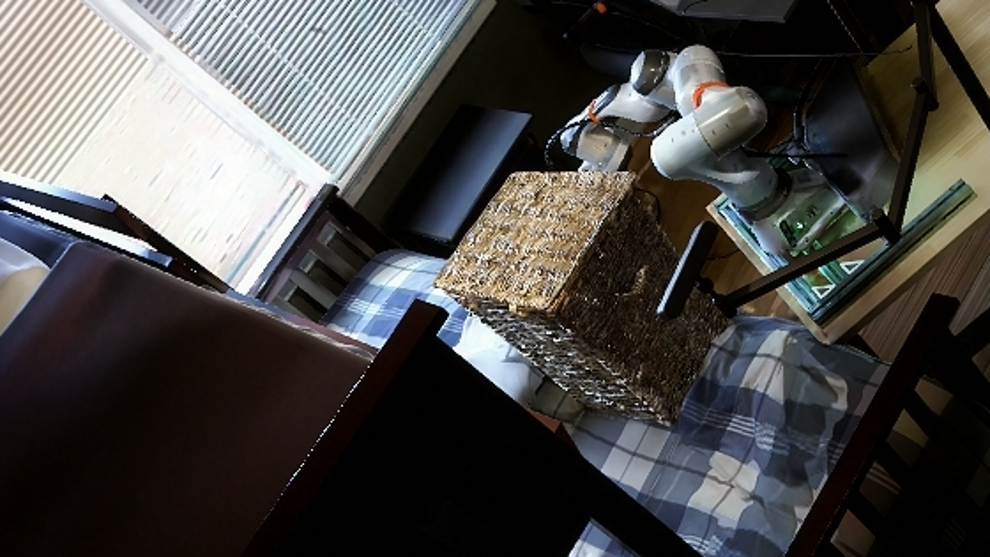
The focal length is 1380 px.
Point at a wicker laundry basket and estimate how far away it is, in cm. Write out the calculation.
Location: (582, 319)
Opposite edges: (493, 196), (703, 363)
Size in the image = √((703 − 493)² + (363 − 196)²) = 268 px
Actual size ≈ 58.4 cm
Distance from the camera = focal length × actual size ÷ size in the image = 1380 × 58.4 ÷ 268 = 300.7 cm
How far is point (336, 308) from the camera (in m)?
4.049
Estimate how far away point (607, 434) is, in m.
3.135
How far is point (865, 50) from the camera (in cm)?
323.6
